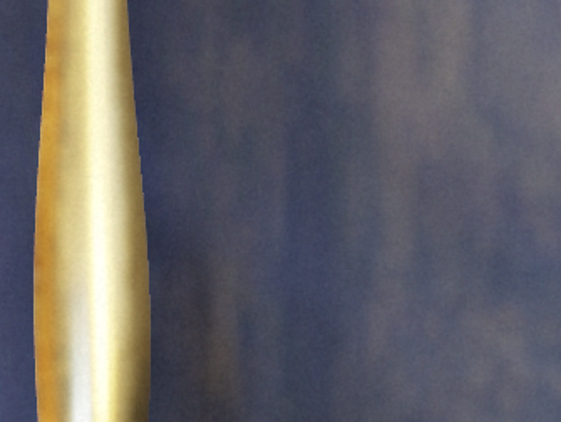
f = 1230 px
1. Looking at this photo, is the point at (230, 334) farther from the camera than the point at (134, 370)? Return a boolean.
true
2. If you stretched a string from the point at (134, 370) straight to the point at (49, 201), how long would it be?
approximately 1.8 centimeters
3. Looking at this photo, what's the depth of the point at (220, 355)?
approximately 14.8 centimeters
4. Give the depth of the point at (441, 9) relative to the camera.
approximately 13.1 centimeters
5. Give an estimate of the distance between the point at (441, 9) and the point at (488, 96).
approximately 1.0 centimeters
6. Can you tell how far the point at (119, 300) is from the camera?
approximately 11.4 centimeters
7. Find the real distance, not the image one, between the point at (220, 355) and the point at (230, 334).
approximately 0.3 centimeters
8. Checking: how far is the point at (49, 201) from my camera right now?
approximately 11.4 centimeters
